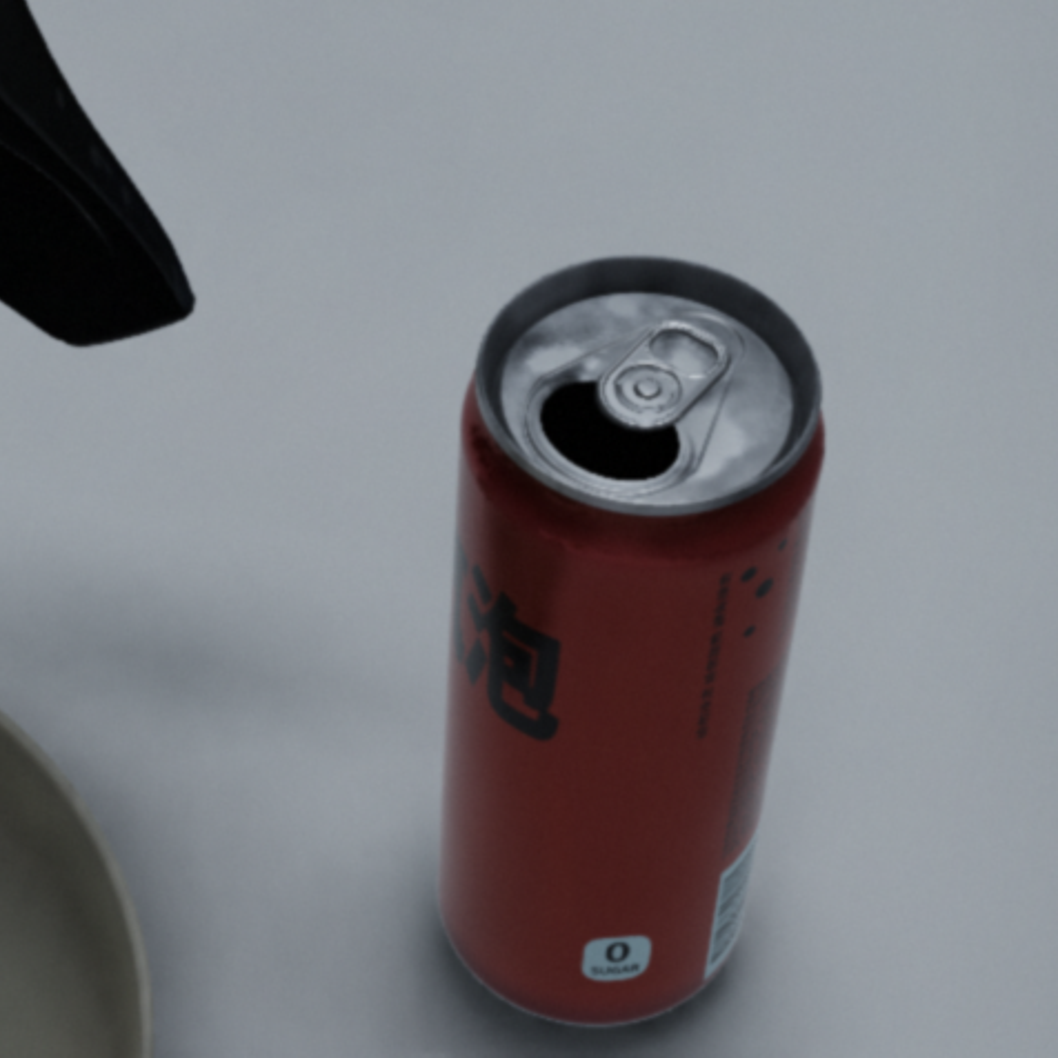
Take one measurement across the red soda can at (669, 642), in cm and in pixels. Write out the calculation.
Real size ≈ 5.6 cm
Edges: (449, 631), (790, 649)
Apparent size = √((790 − 449)² + (649 − 631)²) = 341 px
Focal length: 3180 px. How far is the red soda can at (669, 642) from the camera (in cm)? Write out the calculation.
Distance from the camera = focal length × real size / apparent size = 3180 × 5.6 / 341 = 52.2 cm
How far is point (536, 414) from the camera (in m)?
0.491
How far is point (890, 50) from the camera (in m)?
0.774
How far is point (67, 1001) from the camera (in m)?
0.572
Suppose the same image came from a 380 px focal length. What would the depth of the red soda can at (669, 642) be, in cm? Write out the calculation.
Distance from the camera = focal length × real size / apparent size = 380 × 5.6 / 341 = 6.2 cm
